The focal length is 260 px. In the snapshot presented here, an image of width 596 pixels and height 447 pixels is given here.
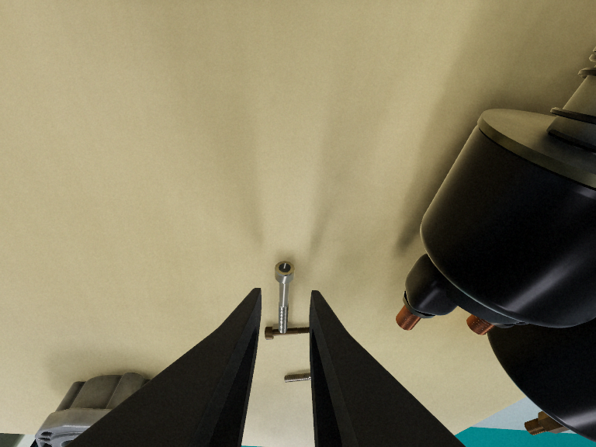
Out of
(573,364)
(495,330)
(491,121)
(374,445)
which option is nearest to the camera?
(374,445)

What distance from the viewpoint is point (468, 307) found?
0.08 meters

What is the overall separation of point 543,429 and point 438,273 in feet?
0.33

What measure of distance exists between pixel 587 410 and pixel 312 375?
93 millimetres

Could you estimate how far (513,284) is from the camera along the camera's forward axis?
61 millimetres

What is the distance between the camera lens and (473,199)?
0.207 feet

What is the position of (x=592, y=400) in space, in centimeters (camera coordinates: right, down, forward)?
(9.7, 5.8, 8.4)

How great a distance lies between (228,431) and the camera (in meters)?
0.08

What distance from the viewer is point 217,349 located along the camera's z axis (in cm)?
6.2

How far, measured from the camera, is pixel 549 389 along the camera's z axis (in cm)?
9.4

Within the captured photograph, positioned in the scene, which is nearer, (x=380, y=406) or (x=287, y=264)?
(x=380, y=406)

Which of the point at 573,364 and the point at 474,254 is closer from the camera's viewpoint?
the point at 474,254

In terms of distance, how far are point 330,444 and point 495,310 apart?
6.1cm

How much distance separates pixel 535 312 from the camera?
62 mm

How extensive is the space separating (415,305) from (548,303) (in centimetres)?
3.7

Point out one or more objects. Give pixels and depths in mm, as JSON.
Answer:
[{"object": "thin dark brown bolt", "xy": [295, 330], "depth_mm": 151}, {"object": "silver-grey bolt", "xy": [289, 272], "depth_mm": 115}]

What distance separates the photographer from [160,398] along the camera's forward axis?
0.155 feet

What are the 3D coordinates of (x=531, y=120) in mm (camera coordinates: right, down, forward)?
(64, -28, 70)
